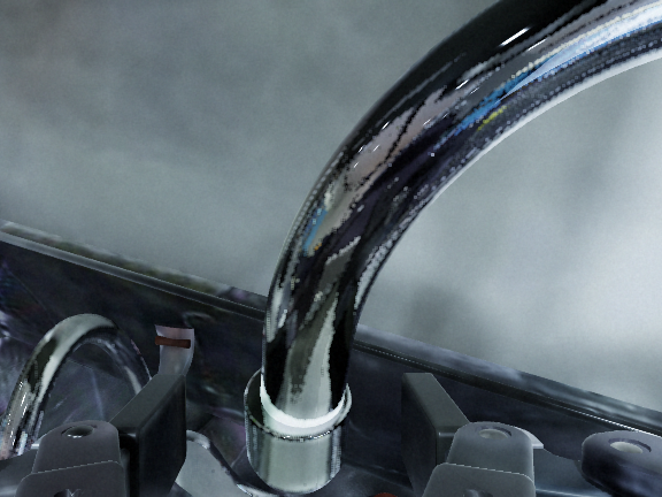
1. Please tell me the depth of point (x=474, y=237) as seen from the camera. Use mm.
246 millimetres
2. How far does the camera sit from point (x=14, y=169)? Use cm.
33.9 centimetres
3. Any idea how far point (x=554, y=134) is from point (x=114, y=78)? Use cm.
21.1 centimetres
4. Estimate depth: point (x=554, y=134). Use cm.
21.2 centimetres
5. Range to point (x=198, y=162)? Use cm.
28.2 centimetres
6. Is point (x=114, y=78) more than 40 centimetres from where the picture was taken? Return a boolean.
False
